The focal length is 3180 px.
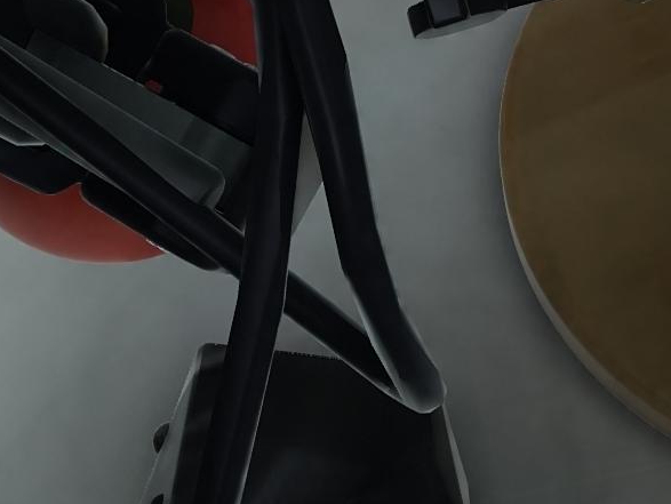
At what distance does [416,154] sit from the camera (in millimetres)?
691

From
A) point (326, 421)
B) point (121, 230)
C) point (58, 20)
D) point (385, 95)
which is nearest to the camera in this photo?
point (58, 20)

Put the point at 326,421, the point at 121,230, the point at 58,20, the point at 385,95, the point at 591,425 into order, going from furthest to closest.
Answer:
the point at 385,95 → the point at 591,425 → the point at 326,421 → the point at 121,230 → the point at 58,20

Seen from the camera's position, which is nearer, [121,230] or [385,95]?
[121,230]

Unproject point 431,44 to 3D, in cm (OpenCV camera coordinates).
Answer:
(2.1, -4.6, 70.5)

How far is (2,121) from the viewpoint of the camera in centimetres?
42.5

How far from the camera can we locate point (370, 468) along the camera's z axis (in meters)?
0.603

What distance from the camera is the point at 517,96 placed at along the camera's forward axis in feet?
2.228

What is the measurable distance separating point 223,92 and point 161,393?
248mm

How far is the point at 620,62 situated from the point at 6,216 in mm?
196

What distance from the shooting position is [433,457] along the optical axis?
601 millimetres

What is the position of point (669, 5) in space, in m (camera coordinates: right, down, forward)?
(0.072, -0.053, 0.687)

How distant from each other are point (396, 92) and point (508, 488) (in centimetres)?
9.9

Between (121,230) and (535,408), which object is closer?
(121,230)

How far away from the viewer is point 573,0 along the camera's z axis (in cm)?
69.0

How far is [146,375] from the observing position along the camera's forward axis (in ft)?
2.195

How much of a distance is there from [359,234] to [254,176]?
0.044 feet

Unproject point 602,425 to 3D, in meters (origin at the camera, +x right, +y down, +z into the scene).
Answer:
(0.055, 0.036, 0.657)

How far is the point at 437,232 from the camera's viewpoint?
68.1 centimetres

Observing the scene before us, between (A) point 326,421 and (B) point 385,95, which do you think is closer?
(A) point 326,421

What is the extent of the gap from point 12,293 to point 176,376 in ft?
0.137

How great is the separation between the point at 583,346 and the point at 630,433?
0.068ft

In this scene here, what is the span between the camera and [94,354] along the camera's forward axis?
0.672 metres
